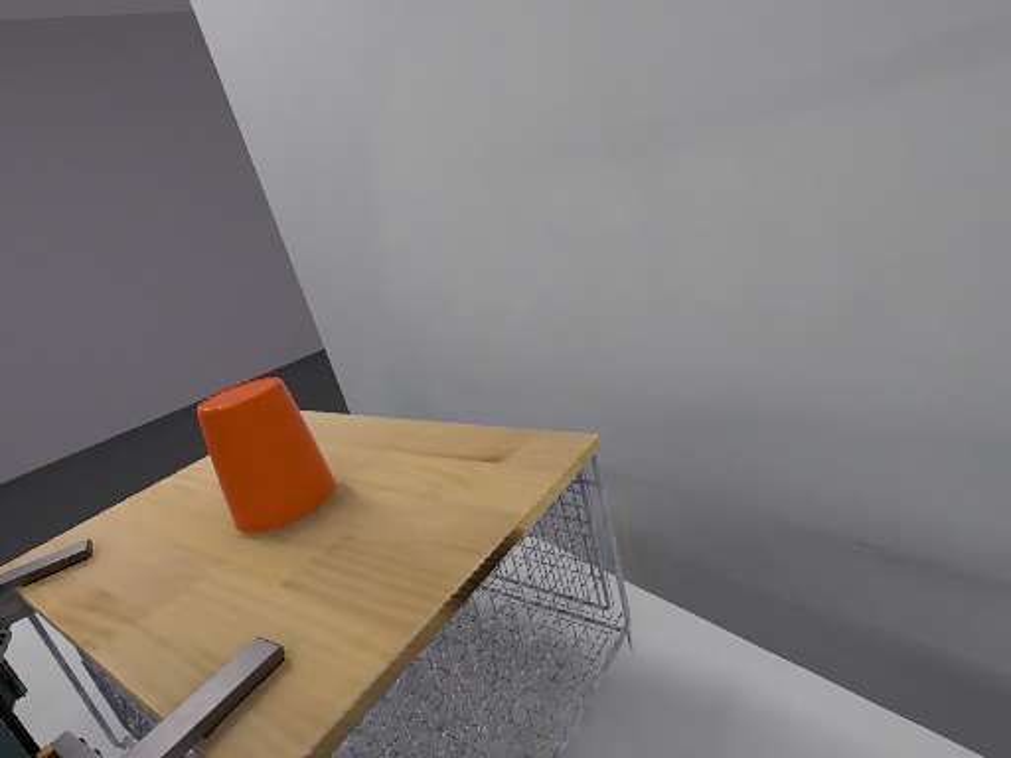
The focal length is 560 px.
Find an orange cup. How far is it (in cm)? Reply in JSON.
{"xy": [261, 447], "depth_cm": 34.7}
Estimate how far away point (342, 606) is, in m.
0.276
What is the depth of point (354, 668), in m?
0.237
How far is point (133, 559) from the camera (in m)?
0.373
